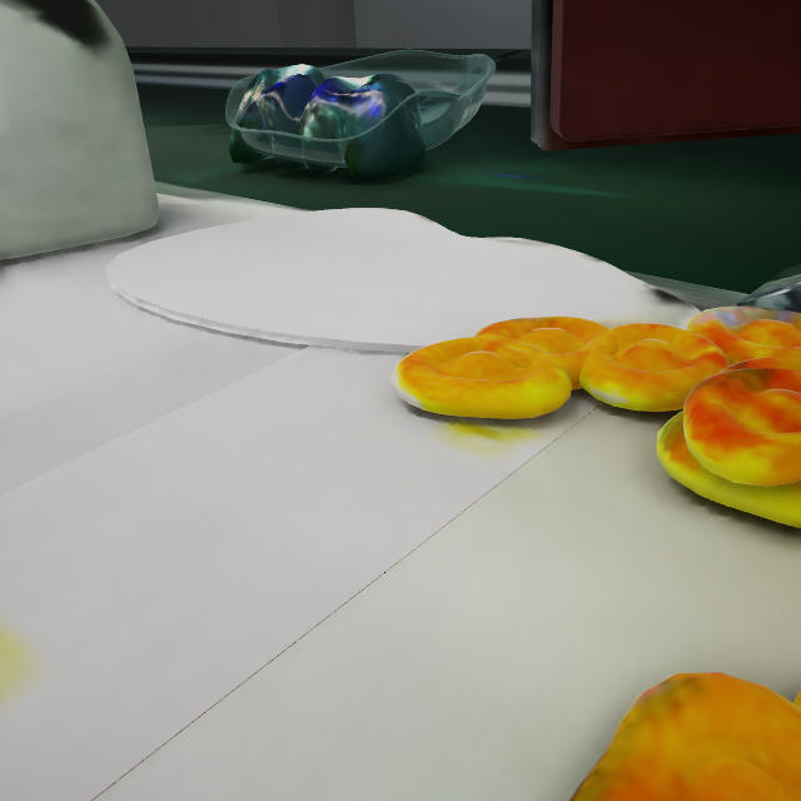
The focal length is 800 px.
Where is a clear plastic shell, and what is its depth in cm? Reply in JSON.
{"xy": [353, 130], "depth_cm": 32.9}
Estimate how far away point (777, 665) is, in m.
0.088
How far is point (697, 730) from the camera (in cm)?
7.3
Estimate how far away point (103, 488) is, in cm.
12.6
